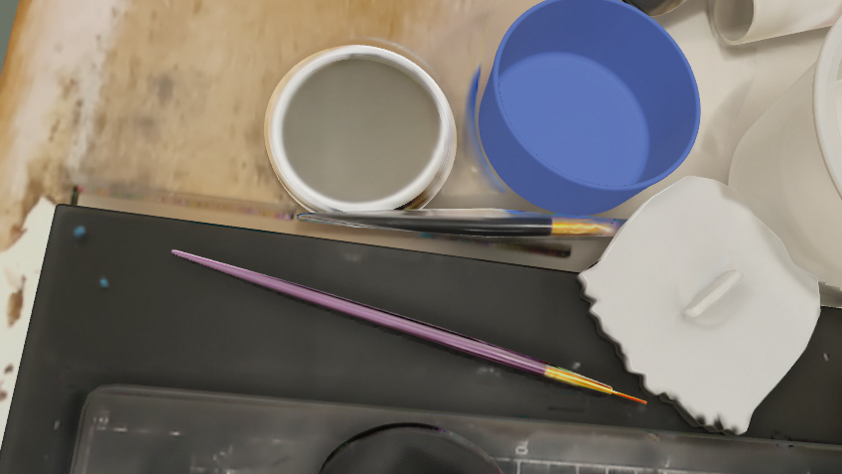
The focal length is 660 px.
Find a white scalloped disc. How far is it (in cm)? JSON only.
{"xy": [712, 316], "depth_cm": 23.5}
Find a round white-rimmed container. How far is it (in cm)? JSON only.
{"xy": [322, 144], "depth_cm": 25.0}
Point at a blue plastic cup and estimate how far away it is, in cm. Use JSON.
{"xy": [634, 116], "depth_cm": 27.7}
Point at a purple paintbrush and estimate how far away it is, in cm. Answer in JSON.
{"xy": [418, 327], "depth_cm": 21.8}
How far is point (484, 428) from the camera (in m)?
0.217
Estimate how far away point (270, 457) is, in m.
0.205
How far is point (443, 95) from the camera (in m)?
0.258
